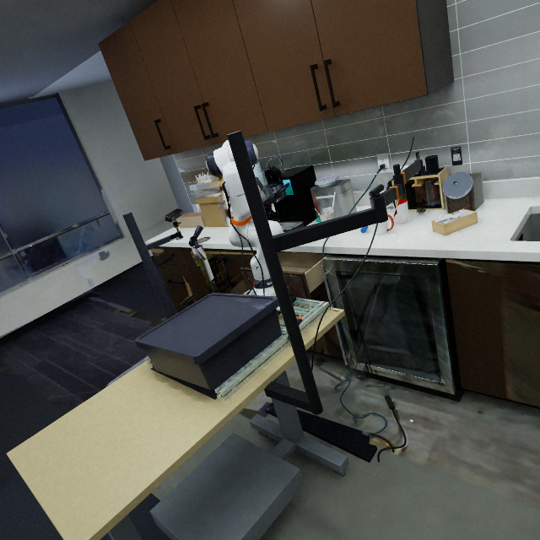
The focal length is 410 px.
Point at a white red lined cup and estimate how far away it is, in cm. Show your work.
Location: (402, 204)
Endpoints: (401, 199), (401, 224)
Size in pixels = 224 - 199 = 25 px
True size ~ 13.8 cm
Distance = focal length * true size / size in pixels = 410 * 13.8 / 25 = 226.3 cm
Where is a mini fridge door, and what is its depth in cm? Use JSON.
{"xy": [378, 331], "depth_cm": 212.2}
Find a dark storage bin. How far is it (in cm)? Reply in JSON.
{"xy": [221, 346], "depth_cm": 135.4}
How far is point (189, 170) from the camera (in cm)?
357.8
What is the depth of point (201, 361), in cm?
130.1
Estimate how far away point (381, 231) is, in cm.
205.5
